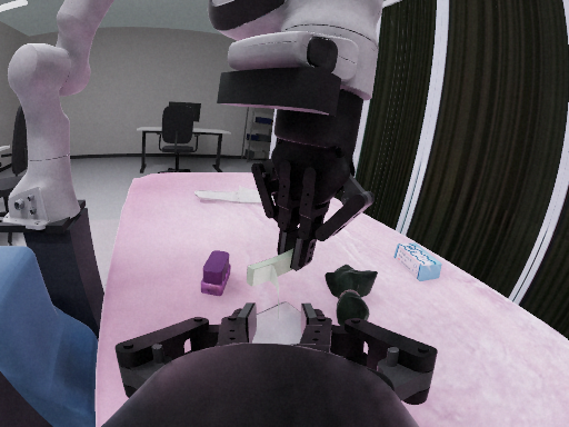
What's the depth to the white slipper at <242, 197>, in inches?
29.4
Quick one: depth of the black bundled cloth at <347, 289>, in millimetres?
349
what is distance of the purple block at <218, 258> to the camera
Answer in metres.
0.358
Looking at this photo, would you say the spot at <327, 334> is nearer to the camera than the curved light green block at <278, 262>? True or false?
True.
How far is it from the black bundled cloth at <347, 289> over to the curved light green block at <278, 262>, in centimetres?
16.2
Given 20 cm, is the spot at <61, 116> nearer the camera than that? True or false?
False.
